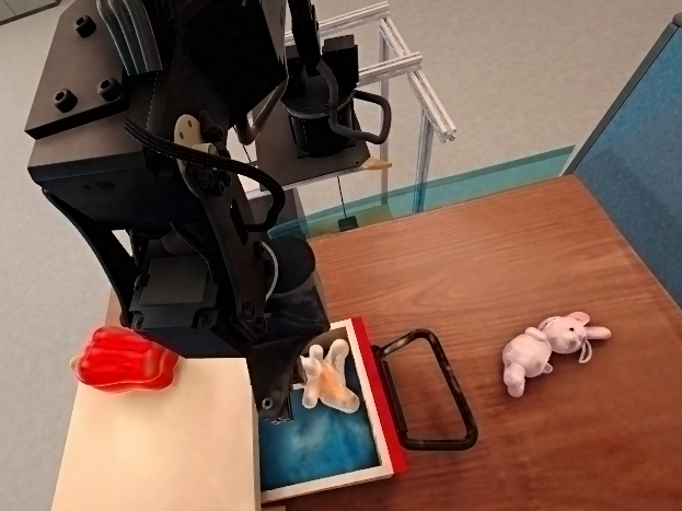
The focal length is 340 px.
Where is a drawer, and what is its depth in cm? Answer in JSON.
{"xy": [383, 415], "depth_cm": 23.6}
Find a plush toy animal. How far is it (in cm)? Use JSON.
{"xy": [335, 396], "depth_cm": 26.7}
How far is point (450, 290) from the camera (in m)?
0.362
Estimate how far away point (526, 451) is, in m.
0.281
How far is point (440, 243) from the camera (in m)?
0.392
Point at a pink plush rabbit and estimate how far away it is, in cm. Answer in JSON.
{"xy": [566, 339], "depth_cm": 28.2}
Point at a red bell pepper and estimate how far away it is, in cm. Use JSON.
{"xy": [152, 363], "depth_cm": 23.3}
